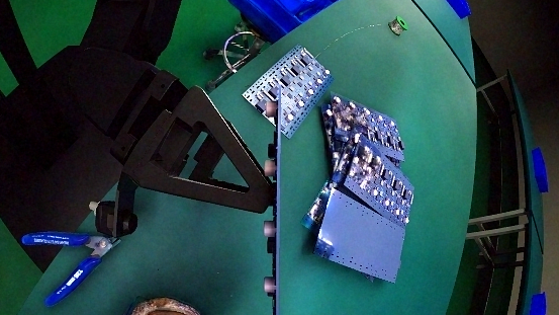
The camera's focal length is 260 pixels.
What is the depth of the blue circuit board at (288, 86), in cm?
45.4
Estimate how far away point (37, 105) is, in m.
0.366
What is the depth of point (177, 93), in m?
0.168
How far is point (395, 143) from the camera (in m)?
0.517
